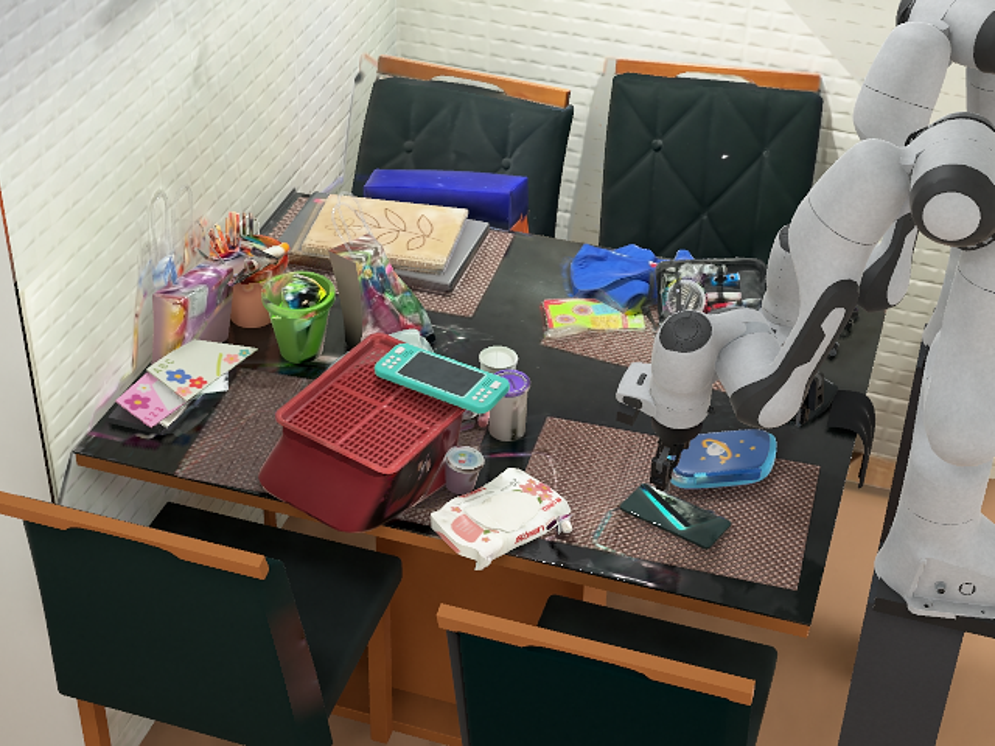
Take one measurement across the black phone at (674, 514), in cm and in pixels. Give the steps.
Real size ≈ 16.1 cm
Endpoints: (629, 494), (721, 536)
Size in the image = √((721 - 629)² + (536 - 494)²) = 101 px
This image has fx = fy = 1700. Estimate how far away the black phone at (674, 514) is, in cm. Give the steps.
Distance from the camera = focal length × real size / size in the image = 1700 × 16.1 / 101 = 271.0 cm
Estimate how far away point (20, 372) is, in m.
2.632
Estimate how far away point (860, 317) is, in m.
3.074
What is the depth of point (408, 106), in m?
3.584
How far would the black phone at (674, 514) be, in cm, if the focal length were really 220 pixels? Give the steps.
Distance from the camera = focal length × real size / size in the image = 220 × 16.1 / 101 = 35.1 cm
